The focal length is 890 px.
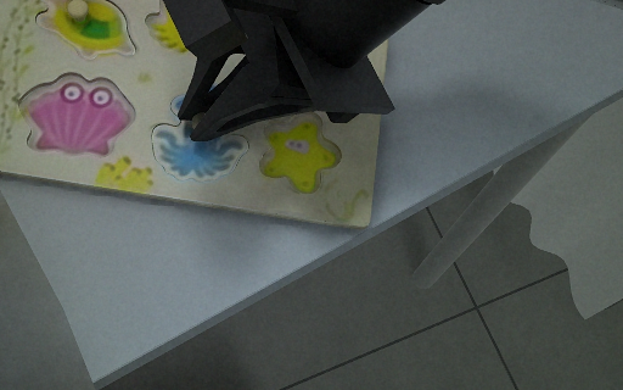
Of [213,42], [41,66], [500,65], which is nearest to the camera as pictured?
[213,42]

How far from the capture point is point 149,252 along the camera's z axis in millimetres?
491

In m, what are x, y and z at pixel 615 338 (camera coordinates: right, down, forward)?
(0.441, 0.208, 1.295)

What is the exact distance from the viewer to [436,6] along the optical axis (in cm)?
57.4

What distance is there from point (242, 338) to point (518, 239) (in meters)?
0.44

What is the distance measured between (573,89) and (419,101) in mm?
102

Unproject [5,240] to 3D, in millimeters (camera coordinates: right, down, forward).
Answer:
(-35, 5, 101)

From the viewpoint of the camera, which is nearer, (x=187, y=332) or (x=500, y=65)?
(x=187, y=332)

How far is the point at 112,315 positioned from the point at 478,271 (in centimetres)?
90.2

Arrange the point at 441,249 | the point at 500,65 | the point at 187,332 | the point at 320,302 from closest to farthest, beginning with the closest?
1. the point at 187,332
2. the point at 500,65
3. the point at 441,249
4. the point at 320,302

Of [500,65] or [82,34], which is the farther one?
[500,65]

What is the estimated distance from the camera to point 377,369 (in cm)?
123.4

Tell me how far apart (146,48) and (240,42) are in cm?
16.1

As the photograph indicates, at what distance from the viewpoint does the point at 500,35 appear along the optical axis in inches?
22.52

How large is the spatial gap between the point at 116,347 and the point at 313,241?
4.82 inches

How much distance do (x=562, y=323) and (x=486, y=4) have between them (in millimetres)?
818

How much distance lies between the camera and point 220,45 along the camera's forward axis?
1.241 feet

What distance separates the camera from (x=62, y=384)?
0.354 feet

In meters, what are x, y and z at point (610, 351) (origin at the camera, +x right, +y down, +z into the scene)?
(0.431, 0.226, 1.287)

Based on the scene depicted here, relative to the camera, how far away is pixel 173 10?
1.211ft

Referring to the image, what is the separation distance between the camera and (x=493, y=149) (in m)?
0.54

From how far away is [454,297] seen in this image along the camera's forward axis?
4.220 feet

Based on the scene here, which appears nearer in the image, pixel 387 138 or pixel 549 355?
pixel 387 138
